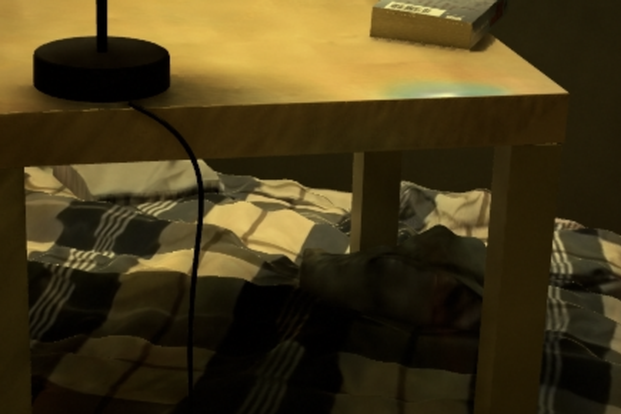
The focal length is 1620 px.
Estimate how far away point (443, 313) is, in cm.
194.0
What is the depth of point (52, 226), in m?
2.204
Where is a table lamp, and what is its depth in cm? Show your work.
Location: (142, 72)
Endpoints: (34, 51), (168, 51)
Size in pixels = 168 - 34 = 134 px
Real size ~ 11.8 cm
Depth = focal length * real size / size in pixels = 1620 * 11.8 / 134 = 142.7 cm
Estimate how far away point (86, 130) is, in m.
1.391
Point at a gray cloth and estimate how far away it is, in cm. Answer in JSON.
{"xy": [389, 283], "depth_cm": 194.7}
